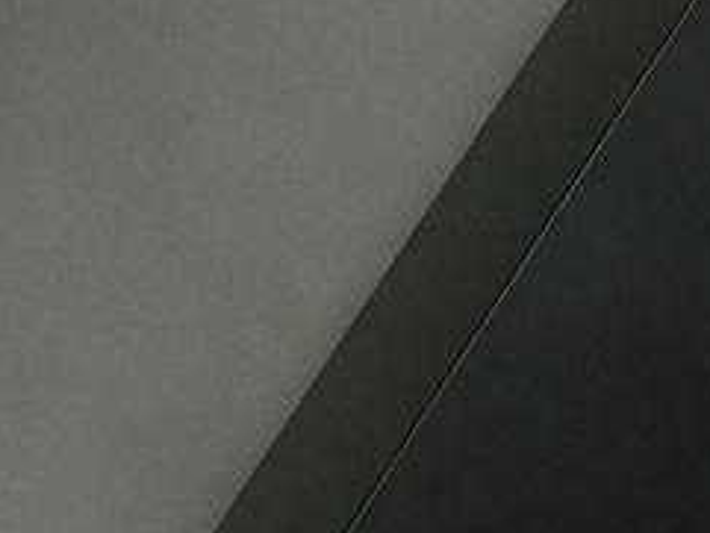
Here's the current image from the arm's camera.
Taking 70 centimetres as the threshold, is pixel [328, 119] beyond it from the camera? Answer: yes
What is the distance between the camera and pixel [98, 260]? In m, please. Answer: about 0.90 metres
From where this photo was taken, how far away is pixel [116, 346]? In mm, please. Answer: about 913 millimetres
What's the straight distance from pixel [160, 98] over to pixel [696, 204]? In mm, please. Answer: about 353 millimetres
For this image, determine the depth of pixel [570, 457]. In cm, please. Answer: about 73 centimetres
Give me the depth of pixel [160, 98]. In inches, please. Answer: about 36 inches
